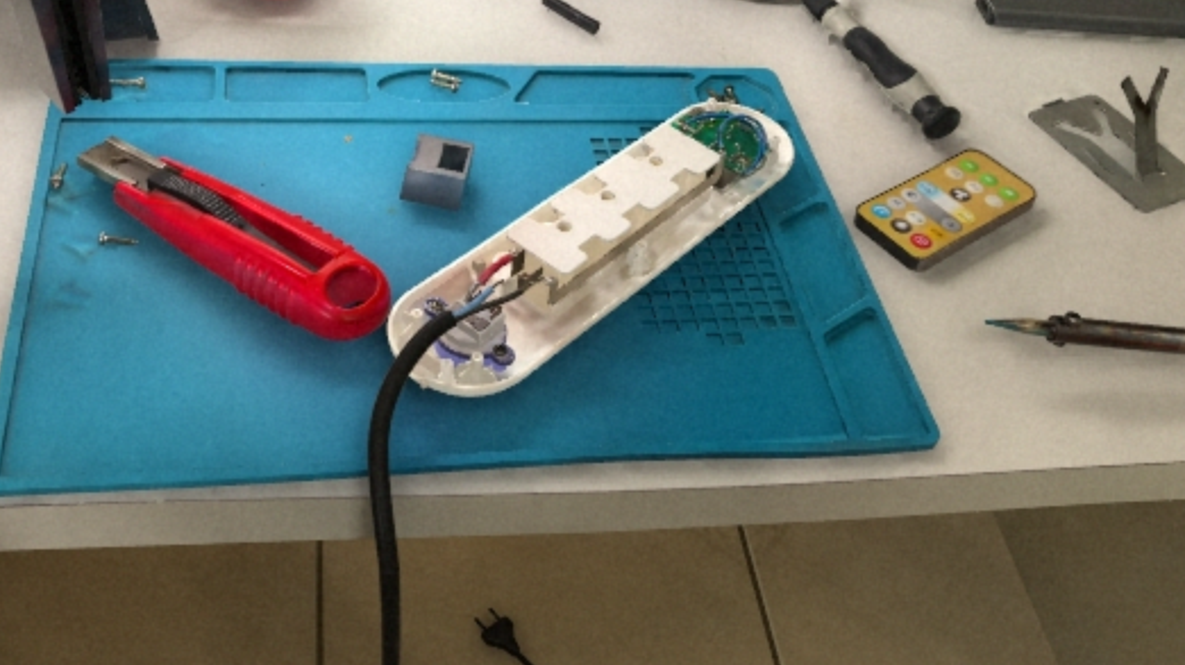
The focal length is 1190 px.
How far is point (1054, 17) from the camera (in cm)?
63.5
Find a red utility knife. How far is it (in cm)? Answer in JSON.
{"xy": [173, 207], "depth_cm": 43.6}
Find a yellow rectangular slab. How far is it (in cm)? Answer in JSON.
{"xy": [981, 196], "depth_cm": 52.7}
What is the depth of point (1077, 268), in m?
0.515
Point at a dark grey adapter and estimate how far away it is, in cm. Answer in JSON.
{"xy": [1006, 1], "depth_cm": 63.4}
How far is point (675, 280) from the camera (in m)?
0.475
